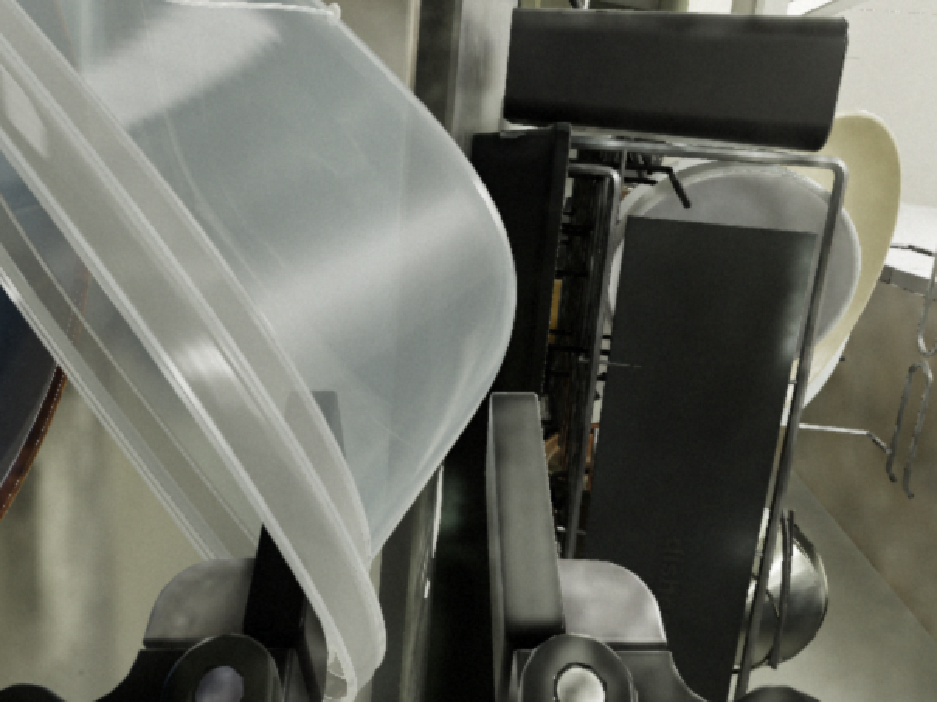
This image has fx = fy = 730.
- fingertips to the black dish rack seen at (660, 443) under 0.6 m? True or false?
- true
